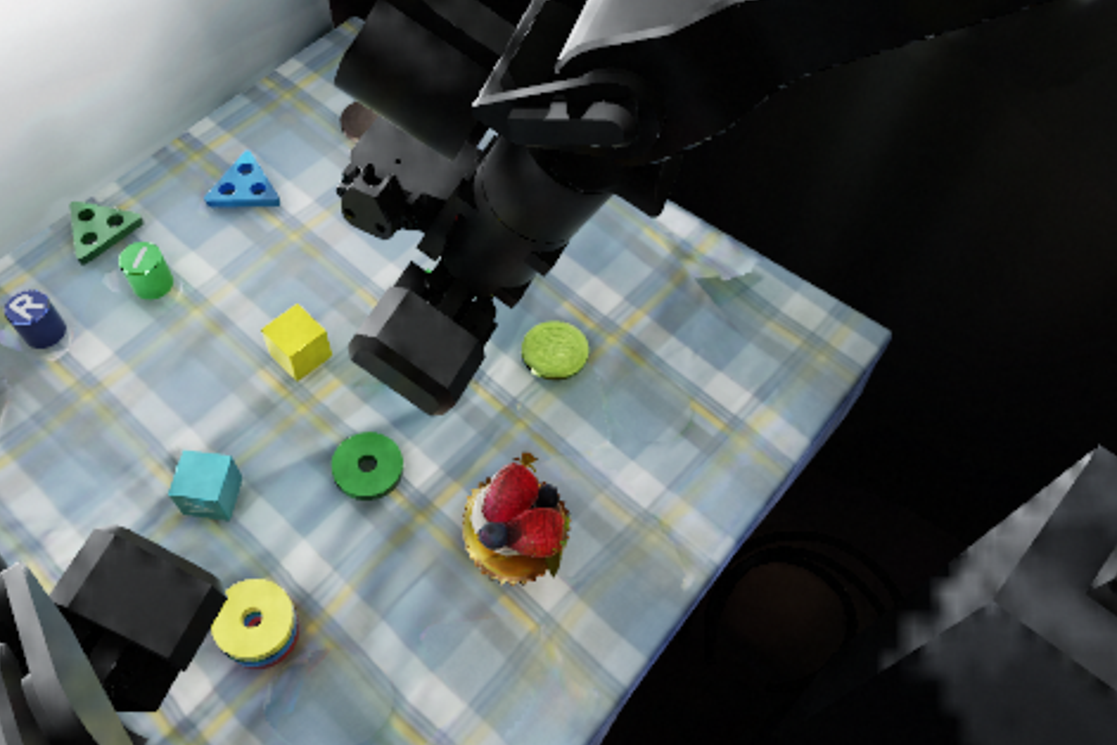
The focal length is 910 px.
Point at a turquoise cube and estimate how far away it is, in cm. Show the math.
Pixel: (209, 473)
Opposite edges: (173, 478), (239, 491)
Size in the image = √((239 − 173)² + (491 − 478)²) = 67 px
Physical size ≈ 3.9 cm
Depth = focal length × physical size ÷ size in the image = 910 × 3.9 ÷ 67 = 53.0 cm
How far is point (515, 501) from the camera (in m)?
0.475
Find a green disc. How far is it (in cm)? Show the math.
Pixel: (387, 463)
Opposite edges: (332, 466), (403, 466)
Size in the image = 403 − 332 = 71 px
Physical size ≈ 4.3 cm
Depth = focal length × physical size ÷ size in the image = 910 × 4.3 ÷ 71 = 55.1 cm
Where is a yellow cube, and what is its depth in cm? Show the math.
Pixel: (283, 338)
Opposite edges: (278, 315), (317, 367)
Size in the image = √((317 − 278)² + (367 − 315)²) = 65 px
Physical size ≈ 4.1 cm
Depth = focal length × physical size ÷ size in the image = 910 × 4.1 ÷ 65 = 57.4 cm
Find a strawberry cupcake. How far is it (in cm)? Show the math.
Pixel: (534, 530)
Opposite edges: (486, 482), (545, 571)
Size in the image = √((545 − 486)² + (571 − 482)²) = 107 px
Physical size ≈ 6.1 cm
Depth = focal length × physical size ÷ size in the image = 910 × 6.1 ÷ 107 = 51.9 cm
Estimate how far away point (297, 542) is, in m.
0.541
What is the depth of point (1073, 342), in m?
0.958
